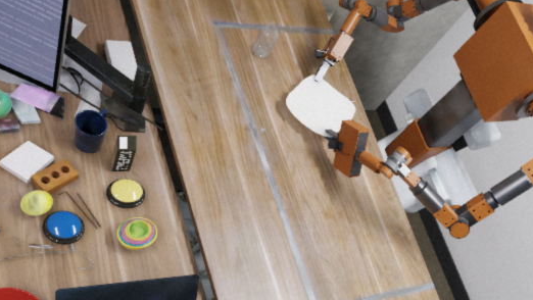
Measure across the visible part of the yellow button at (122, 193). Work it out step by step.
Actual size ≈ 9.7 cm
Endpoints: (106, 193), (144, 193)
Size in the image = 144 - 106 = 38 px
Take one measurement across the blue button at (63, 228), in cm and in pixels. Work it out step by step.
Actual size ≈ 8.4 cm
Endpoints: (63, 211), (63, 244)
Size in the image = 244 - 211 = 33 px
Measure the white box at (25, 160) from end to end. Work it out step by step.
Actual size ≈ 9.7 cm
Endpoints: (12, 173), (40, 147)
Size in the image = √((40 - 12)² + (173 - 147)²) = 38 px
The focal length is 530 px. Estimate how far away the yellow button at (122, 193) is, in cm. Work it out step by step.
Depth = focal length × actual size / size in the image = 530 × 9.7 / 38 = 135.3 cm
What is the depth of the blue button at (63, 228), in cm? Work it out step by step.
Depth = focal length × actual size / size in the image = 530 × 8.4 / 33 = 134.9 cm
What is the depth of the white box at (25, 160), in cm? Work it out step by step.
Depth = focal length × actual size / size in the image = 530 × 9.7 / 38 = 135.3 cm
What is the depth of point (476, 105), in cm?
178.9
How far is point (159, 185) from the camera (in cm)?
152.7
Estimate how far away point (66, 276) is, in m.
1.313
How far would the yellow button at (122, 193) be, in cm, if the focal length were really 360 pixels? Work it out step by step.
Depth = focal length × actual size / size in the image = 360 × 9.7 / 38 = 91.9 cm
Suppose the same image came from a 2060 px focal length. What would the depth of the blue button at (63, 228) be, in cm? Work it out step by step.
Depth = focal length × actual size / size in the image = 2060 × 8.4 / 33 = 524.4 cm
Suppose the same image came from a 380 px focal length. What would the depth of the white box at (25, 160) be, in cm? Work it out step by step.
Depth = focal length × actual size / size in the image = 380 × 9.7 / 38 = 97.0 cm
